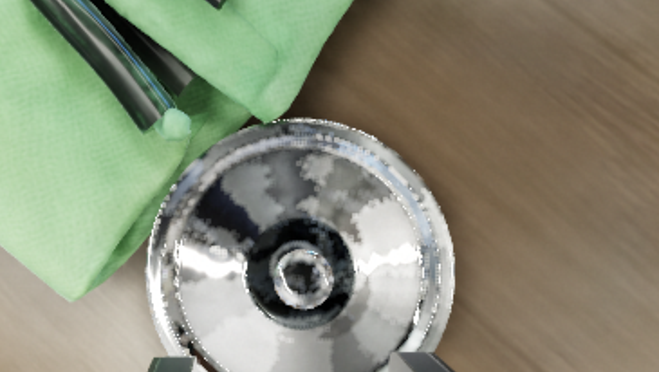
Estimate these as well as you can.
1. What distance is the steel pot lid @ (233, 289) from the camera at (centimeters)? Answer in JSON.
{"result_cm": 14.2}
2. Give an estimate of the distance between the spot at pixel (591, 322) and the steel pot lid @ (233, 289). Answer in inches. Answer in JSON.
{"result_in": 4.5}
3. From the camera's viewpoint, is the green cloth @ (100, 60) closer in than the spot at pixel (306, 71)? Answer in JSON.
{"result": true}
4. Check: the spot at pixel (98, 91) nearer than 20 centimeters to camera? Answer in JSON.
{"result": true}
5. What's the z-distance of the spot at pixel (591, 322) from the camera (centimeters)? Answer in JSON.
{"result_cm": 16.7}
